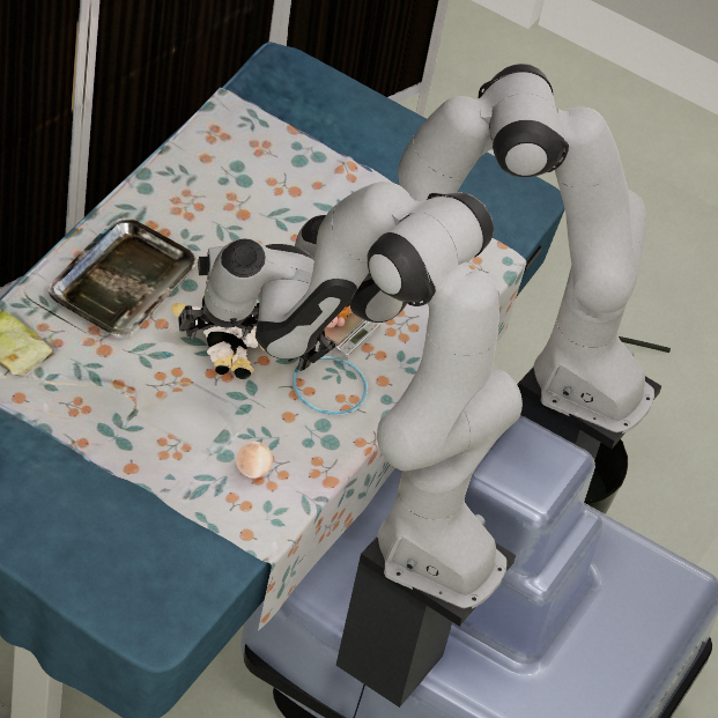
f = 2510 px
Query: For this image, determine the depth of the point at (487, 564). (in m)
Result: 4.19
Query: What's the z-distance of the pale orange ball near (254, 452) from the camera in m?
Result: 4.29
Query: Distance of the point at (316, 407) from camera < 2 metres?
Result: nope
